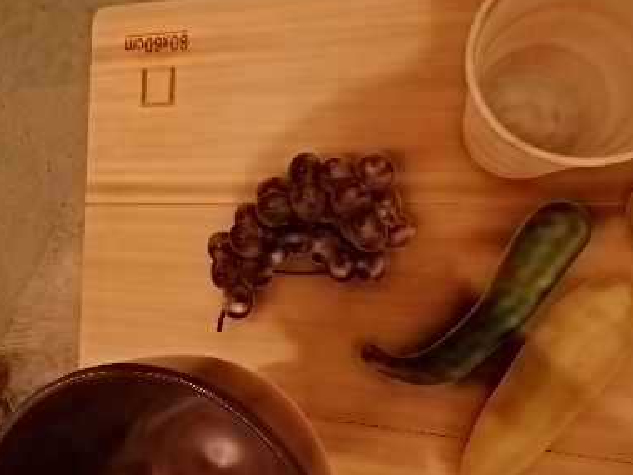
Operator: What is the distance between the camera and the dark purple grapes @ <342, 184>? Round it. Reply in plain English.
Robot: Somewhere near 0.23 meters.
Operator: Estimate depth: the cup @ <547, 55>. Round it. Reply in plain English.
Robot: Roughly 0.22 meters from the viewpoint.
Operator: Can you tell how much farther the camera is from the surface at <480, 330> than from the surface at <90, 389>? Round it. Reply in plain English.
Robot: Roughly 0.07 meters farther from the camera.
